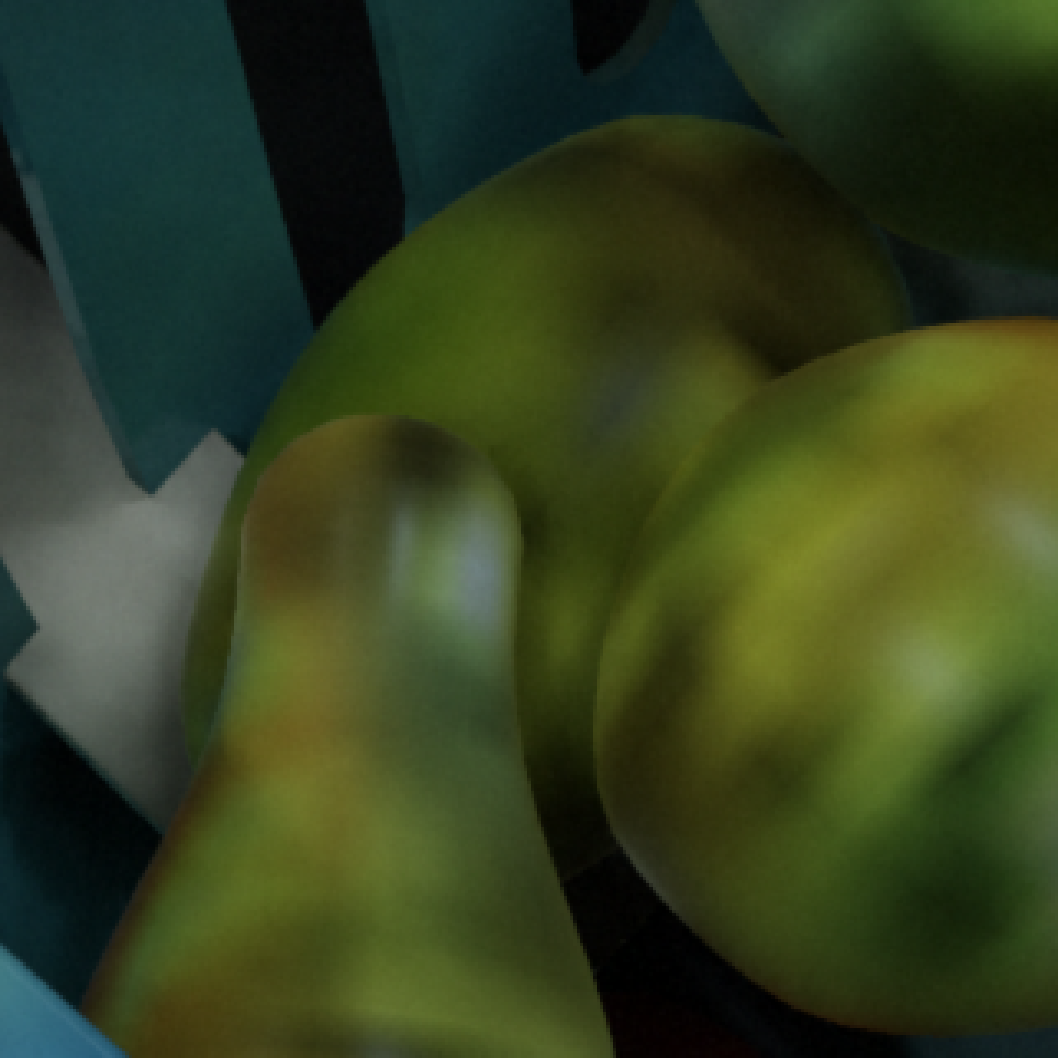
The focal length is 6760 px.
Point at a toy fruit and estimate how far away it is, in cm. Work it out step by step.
Location: (838, 782)
Edge pixels: (899, 332), (899, 1034)
Apparent size = 1034 − 332 = 702 px
True size ≈ 4.5 cm
Depth = focal length × true size ÷ apparent size = 6760 × 4.5 ÷ 702 = 43.3 cm
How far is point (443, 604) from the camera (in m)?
0.434
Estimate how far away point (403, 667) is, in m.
0.431
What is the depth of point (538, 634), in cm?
45.1
